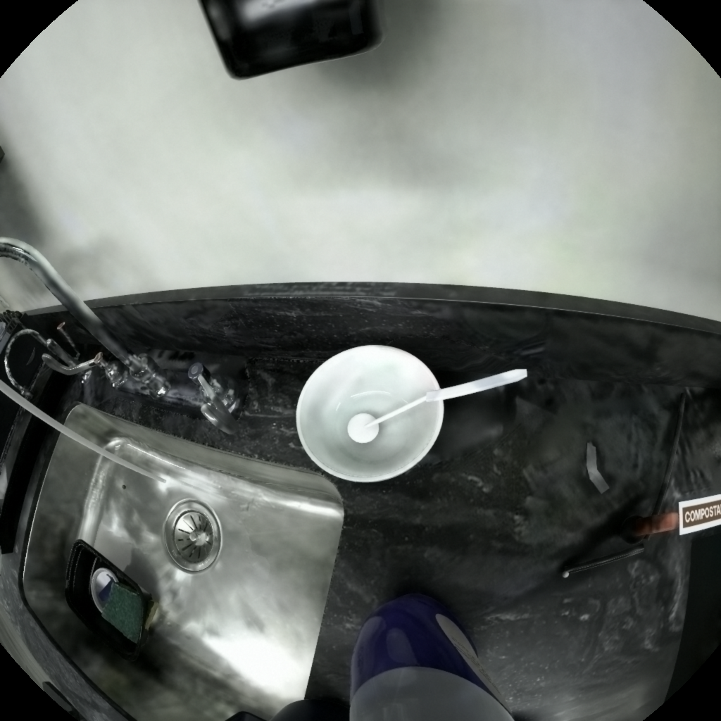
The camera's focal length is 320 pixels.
Which sits further from the lens, the surface at (x=255, y=503) or the faucet spout at pixel (x=64, y=295)?
Options: the surface at (x=255, y=503) | the faucet spout at pixel (x=64, y=295)
the surface at (x=255, y=503)
How far away does the surface at (x=284, y=474) sit from the point where this was shot?
Options: 32 centimetres | 20 centimetres | 8 centimetres | 13 centimetres
32 centimetres
Is the white plastic spoon at pixel (x=365, y=424) more remote from the camera than the faucet handle at pixel (x=216, y=416)?
Options: Yes | No
Yes
How far from the camera would you say the surface at (x=410, y=536) is?
Options: 38 centimetres | 23 centimetres
23 centimetres
Tell me how far into the scene the surface at (x=318, y=648) sits, measured from the camera.
Options: 11 centimetres | 7 centimetres | 18 centimetres
18 centimetres
